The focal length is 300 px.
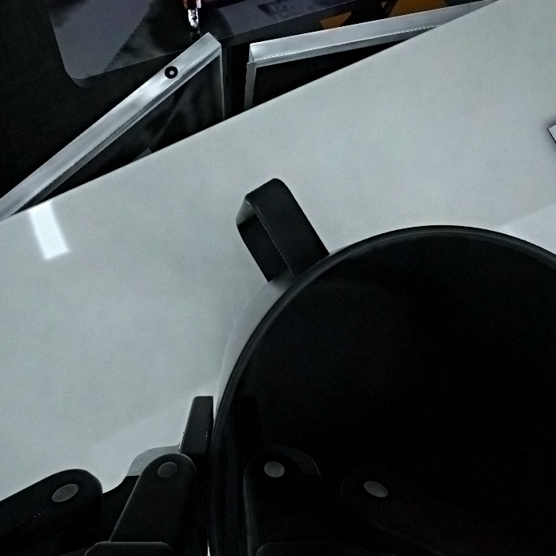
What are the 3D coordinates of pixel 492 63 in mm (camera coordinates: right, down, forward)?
(160, -167, 231)

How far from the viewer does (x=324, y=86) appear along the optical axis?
21.0cm

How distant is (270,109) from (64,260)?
0.18m

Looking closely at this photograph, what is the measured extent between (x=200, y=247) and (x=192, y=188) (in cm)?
4.2

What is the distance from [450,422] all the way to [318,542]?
0.15m

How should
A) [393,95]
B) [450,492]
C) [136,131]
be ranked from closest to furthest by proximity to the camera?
1. [450,492]
2. [393,95]
3. [136,131]

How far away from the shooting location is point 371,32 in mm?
285

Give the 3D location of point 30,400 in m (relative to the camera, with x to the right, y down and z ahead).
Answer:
(-0.157, 0.075, 0.182)

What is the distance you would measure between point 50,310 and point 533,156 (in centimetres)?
35.6

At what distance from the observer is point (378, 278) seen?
167mm

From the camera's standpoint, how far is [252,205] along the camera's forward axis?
84mm

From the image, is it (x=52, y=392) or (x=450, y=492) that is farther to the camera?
(x=52, y=392)

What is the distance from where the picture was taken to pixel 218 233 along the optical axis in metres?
0.20

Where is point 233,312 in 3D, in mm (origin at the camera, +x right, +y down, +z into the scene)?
(-33, 20, 203)

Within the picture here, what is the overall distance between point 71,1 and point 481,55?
1.506ft

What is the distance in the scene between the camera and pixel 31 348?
0.18 meters

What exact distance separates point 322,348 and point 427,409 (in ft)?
0.20

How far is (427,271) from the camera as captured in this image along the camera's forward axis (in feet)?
0.46

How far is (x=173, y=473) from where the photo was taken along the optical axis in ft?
0.22

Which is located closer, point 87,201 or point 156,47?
point 87,201

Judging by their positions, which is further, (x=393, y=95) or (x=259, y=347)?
(x=393, y=95)

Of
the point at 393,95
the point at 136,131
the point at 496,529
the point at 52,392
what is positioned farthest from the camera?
the point at 136,131

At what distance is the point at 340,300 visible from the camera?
171 millimetres
